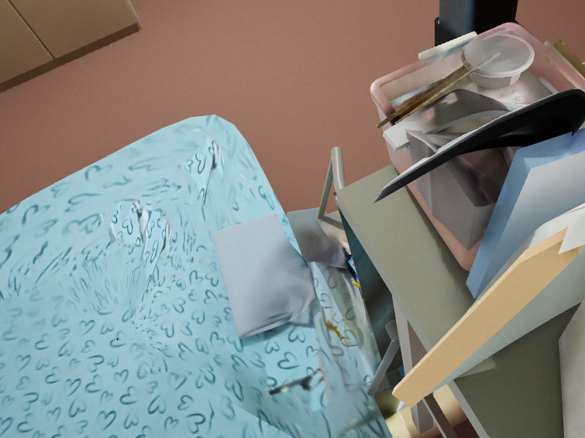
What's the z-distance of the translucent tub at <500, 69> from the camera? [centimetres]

Roughly 59.2 cm.

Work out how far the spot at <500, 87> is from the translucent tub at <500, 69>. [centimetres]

Looks like 2.7 cm.

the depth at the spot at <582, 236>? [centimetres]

Close to 31.6 cm.

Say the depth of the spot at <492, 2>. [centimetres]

Looks like 114.0 cm.

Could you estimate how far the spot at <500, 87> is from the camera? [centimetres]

The camera is 61.2 cm from the spot at <500, 87>.

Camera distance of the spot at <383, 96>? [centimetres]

Maybe 61.9 cm.

